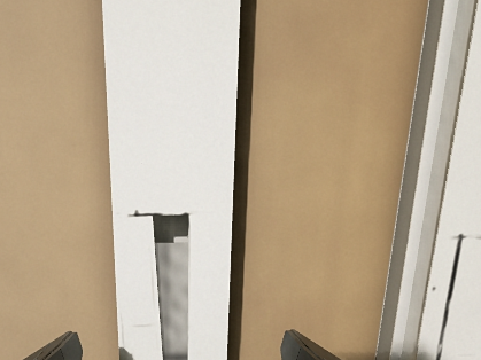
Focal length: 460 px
(1) I need to center on the spot at pixel column 394, row 354. Shift left or right?
Solution: right
(2) Horizontal alignment with the spot at pixel column 147, row 298 requires moving which way, left or right?
Solution: left
(3) By how much should the gripper move forward to bring its tips level with the white slat at column 168, row 134? A rough figure will do. Write numbers in words.
Solution: two inches
(4) What about the spot at pixel column 165, row 263, within 2 inches of the jaw tips? Return a boolean.
Solution: true
